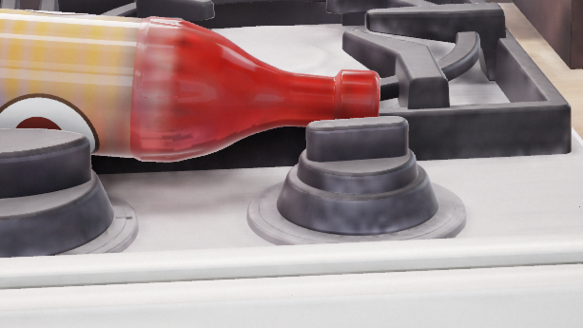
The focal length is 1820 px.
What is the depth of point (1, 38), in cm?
41.0
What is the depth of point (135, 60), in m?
0.41
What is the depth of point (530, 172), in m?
0.43
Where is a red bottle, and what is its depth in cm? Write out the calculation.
Pixel: (63, 60)
Edge pixels: (127, 157), (138, 18)
Span in pixels = sqrt((138 - 127)^2 + (157 - 18)^2) = 139 px
Real span ≈ 3.2 cm
Distance from the camera = focal length * real span / span in pixels = 1820 * 3.2 / 139 = 41.9 cm
